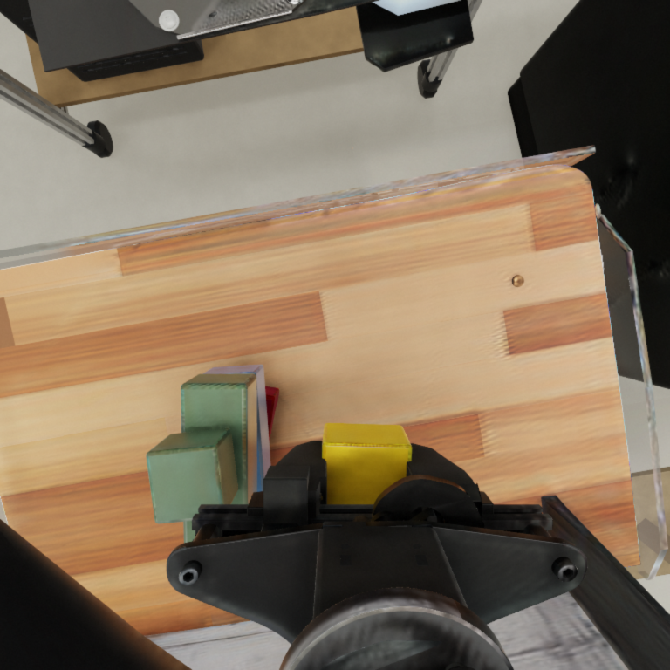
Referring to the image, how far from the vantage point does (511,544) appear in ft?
0.414

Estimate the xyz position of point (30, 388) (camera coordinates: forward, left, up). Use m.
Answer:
(0.320, 0.190, -0.033)

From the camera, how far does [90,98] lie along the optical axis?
26.00 inches

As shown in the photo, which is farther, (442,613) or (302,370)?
(302,370)

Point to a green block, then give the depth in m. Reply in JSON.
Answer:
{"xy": [224, 399], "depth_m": 0.231}

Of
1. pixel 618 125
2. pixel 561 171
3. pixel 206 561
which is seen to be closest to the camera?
pixel 206 561

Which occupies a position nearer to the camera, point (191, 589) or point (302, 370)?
point (191, 589)

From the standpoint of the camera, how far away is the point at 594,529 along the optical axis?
1.075 feet

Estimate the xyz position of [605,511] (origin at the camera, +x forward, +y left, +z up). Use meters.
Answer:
(0.327, -0.172, -0.112)

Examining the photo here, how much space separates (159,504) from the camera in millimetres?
204

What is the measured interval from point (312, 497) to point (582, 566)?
70mm

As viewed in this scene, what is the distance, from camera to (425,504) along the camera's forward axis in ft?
0.441

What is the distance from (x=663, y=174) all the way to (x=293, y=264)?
1.397 feet

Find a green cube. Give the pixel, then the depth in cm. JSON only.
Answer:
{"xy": [193, 471], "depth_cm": 20.3}

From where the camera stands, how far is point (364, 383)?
0.320m

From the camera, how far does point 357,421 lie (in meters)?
0.322

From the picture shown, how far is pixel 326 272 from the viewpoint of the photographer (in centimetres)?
31.4

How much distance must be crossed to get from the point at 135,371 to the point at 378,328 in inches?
6.01

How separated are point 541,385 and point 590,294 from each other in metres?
0.063
